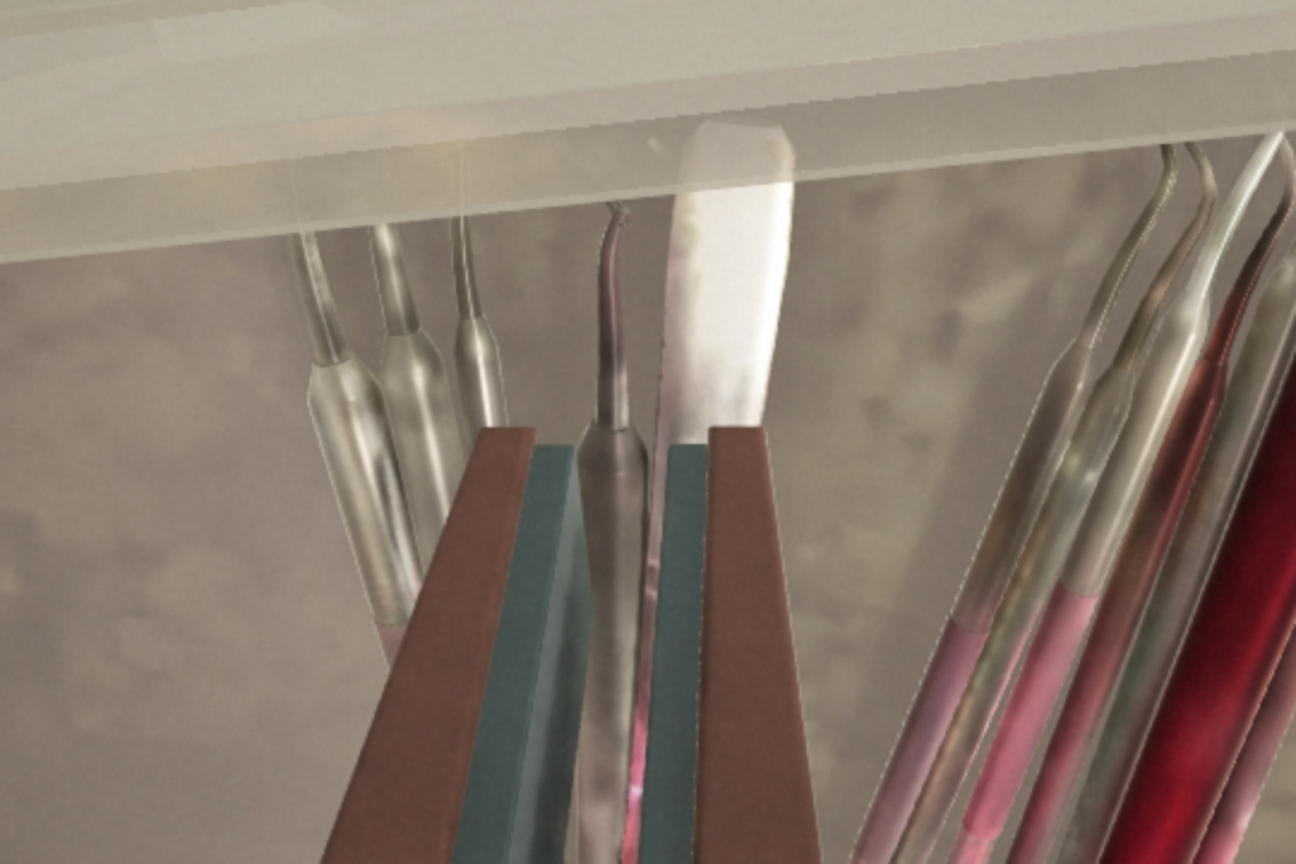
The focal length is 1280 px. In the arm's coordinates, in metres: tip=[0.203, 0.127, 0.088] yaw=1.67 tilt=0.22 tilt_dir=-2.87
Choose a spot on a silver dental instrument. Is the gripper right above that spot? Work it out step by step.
Silver dental instrument: pixel (411, 387)
Going straight down, the gripper lands at: (657, 416)
Error right in the image: about -0.024 m
Error up in the image: about 0.002 m
Image right, in the arm's axes = (cos(yaw), sin(yaw)) = (cos(1.67), sin(1.67)) = (-0.099, 0.995)
Image up, in the arm's axes = (-sin(yaw), cos(yaw)) = (-0.995, -0.099)
Move = error right * image right + error up * image up = -0.024 * (-0.099, 0.995) + 0.002 * (-0.995, -0.099) = (0.000, -0.024) m
Goal = tip + move = (0.203, 0.127) + (0.000, -0.024) = (0.203, 0.103) m
Distance to move = sqrt(0.000^2 + (-0.024)^2) = 0.024 m
Lined up (within 0.02 m)? 0.024 >= 0.02, so no
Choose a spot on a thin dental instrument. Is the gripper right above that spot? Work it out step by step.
Thin dental instrument: pixel (1054, 788)
Going straight down, the gripper lands at: (657, 416)
Error right in the image: about 0.043 m
Error up in the image: about -0.047 m
Image right, in the arm's axes = (cos(yaw), sin(yaw)) = (cos(1.67), sin(1.67)) = (-0.099, 0.995)
Image up, in the arm's axes = (-sin(yaw), cos(yaw)) = (-0.995, -0.099)
Move = error right * image right + error up * image up = 0.043 * (-0.099, 0.995) + (-0.047) * (-0.995, -0.099) = (0.043, 0.047) m
Goal = tip + move = (0.203, 0.127) + (0.043, 0.047) = (0.246, 0.174) m
Distance to move = sqrt(0.043^2 + 0.047^2) = 0.064 m
Lined up (within 0.02 m)? 0.064 >= 0.02, so no
